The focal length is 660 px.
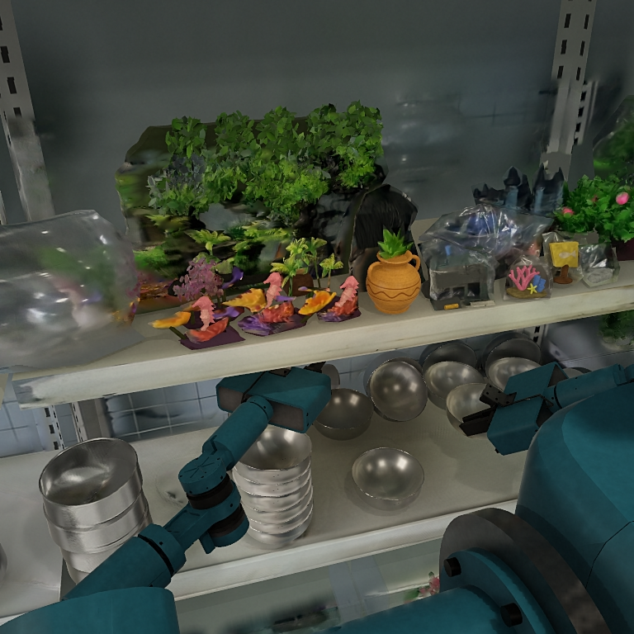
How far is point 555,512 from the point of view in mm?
344

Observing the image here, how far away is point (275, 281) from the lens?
32.94 inches

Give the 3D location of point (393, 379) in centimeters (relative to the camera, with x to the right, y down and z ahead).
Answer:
(14.7, 12.0, 126.3)

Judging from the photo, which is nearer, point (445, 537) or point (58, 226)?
point (445, 537)

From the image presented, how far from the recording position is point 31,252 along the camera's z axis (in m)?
0.786

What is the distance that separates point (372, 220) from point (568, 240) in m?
0.288

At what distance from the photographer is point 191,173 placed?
2.672 feet

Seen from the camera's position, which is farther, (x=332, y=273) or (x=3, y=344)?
(x=332, y=273)

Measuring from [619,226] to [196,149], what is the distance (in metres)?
0.586

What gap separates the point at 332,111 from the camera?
2.736ft

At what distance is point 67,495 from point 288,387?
34.2cm

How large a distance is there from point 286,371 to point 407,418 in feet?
1.195

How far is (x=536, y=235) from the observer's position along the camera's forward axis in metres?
0.924

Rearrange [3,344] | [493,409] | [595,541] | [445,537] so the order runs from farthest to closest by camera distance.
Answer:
[493,409] → [3,344] → [445,537] → [595,541]

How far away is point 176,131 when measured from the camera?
802 mm

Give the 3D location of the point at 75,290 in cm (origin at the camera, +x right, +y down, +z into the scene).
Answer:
(-29.1, -3.2, 79.0)

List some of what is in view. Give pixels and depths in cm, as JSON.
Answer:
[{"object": "coral ornament", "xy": [287, 314], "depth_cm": 85.5}]

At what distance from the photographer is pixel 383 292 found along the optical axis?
0.838 meters
